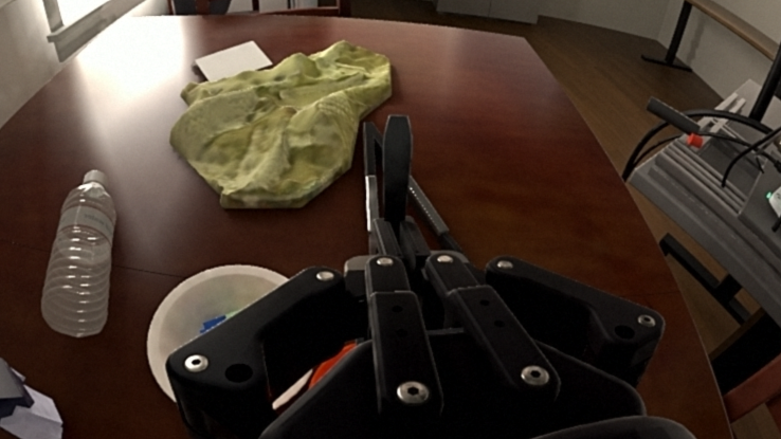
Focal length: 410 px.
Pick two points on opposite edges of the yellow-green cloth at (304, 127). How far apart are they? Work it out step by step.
Actual size ≈ 27.0 cm
Opposite edges: (185, 160), (373, 109)
Apparent size = √((373 − 185)² + (160 − 109)²) = 195 px
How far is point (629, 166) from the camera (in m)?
0.709
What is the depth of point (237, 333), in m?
0.090
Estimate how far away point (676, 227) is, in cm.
140.8
